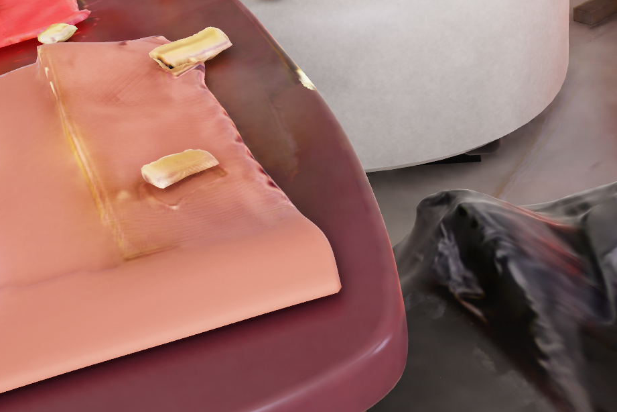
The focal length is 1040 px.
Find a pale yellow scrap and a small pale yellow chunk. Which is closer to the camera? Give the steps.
Pale yellow scrap: pixel (197, 49), depth ~ 47.6 cm
Small pale yellow chunk: pixel (52, 35), depth ~ 52.9 cm
Comparison: 47.6 < 52.9
Answer: pale yellow scrap
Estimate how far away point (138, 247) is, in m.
0.35
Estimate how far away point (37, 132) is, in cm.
43.9
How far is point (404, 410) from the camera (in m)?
0.61
